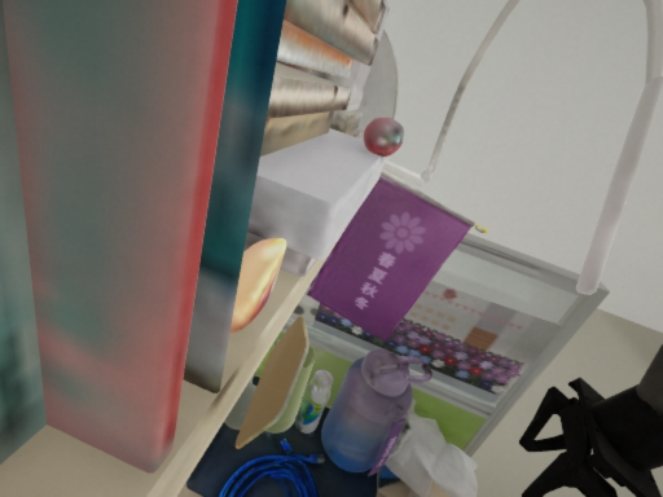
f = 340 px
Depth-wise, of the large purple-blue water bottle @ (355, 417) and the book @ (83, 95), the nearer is the book.
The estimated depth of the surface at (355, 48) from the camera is nineteen centimetres.
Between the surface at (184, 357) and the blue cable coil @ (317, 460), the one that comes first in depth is the surface at (184, 357).
